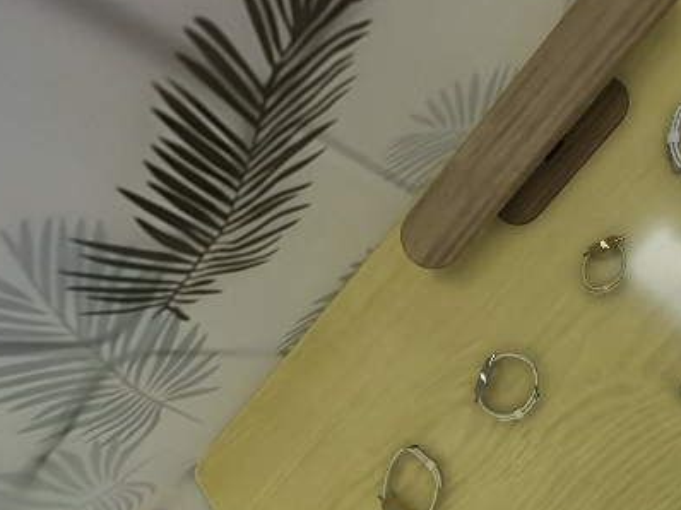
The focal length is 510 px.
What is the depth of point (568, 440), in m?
0.38
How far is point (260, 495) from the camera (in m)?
0.52
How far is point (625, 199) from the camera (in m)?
0.38
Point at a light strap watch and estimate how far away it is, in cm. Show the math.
Location: (490, 361)
Edge pixels: (506, 350), (506, 421)
Size in pixels = 421 - 350 = 71 px
Actual size: about 5.5 cm
Depth = focal length * actual size / size in pixels = 510 * 5.5 / 71 = 39.5 cm
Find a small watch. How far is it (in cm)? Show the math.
Location: (599, 250)
Edge pixels: (603, 240), (603, 294)
Size in pixels = 294 - 240 = 54 px
Actual size: about 4.0 cm
Depth = focal length * actual size / size in pixels = 510 * 4.0 / 54 = 37.8 cm
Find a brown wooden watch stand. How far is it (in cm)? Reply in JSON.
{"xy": [568, 98], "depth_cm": 33.4}
